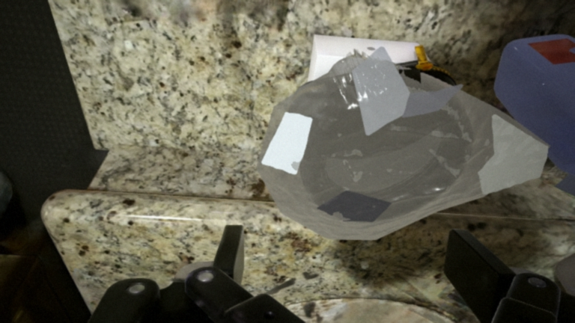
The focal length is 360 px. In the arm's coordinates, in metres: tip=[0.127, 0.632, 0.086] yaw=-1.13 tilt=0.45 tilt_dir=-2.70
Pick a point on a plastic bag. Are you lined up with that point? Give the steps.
Plastic bag: pixel (423, 128)
Where the gripper would land: (322, 111)
Error right in the picture ~ 0.069 m
Error up in the picture ~ -0.007 m
Picture right, in the arm's axes = (cos(yaw), sin(yaw)) = (cos(-1.13), sin(-1.13)) = (0.427, -0.904)
Picture up, in the arm's axes = (-sin(yaw), cos(yaw)) = (0.904, 0.427)
Move = error right * picture right + error up * picture up = 0.069 * (0.427, -0.904) + (-0.007) * (0.904, 0.427) = (0.023, -0.065) m
Goal = tip + move = (0.127, 0.632) + (0.023, -0.065) = (0.150, 0.567) m
Length of the move = sqrt(0.023**2 + (-0.065)**2) = 0.069 m
Lined up (within 0.02 m)? 0.069 >= 0.02, so no
